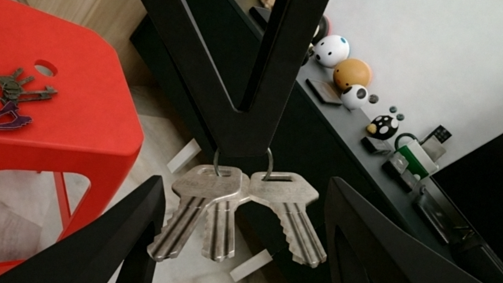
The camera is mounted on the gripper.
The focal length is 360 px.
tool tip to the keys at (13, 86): 43.3 centimetres
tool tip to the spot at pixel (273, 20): 5.5 centimetres
